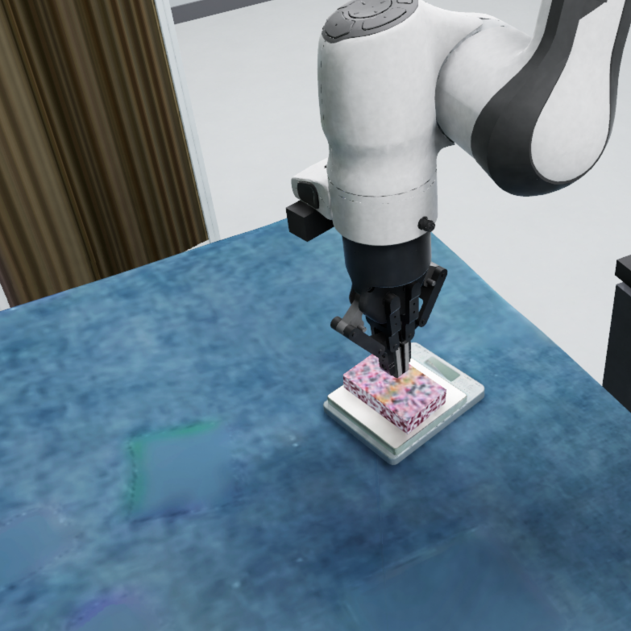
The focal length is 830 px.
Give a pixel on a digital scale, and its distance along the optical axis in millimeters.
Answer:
[390, 445], 777 millimeters

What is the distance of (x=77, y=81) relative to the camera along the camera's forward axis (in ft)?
5.06

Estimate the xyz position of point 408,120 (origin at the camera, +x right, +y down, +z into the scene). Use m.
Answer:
(0.067, -0.141, 0.593)

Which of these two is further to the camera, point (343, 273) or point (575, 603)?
point (343, 273)

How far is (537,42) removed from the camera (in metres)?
0.53

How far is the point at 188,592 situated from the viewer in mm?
703

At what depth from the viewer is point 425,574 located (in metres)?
0.69

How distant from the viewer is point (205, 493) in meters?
0.78

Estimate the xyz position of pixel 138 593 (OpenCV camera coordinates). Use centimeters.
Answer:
(-14.8, 23.3, 70.8)

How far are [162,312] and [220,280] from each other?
85 mm

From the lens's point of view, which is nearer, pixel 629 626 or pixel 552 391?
pixel 629 626

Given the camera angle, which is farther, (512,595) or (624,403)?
(624,403)

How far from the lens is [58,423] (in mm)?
877

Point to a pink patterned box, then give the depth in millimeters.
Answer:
(401, 408), 785 millimeters

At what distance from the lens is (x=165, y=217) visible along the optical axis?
5.938ft

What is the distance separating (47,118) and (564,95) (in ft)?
4.00

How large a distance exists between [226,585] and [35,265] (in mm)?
1115

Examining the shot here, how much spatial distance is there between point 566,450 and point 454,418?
0.11 m

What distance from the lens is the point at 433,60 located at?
596 mm
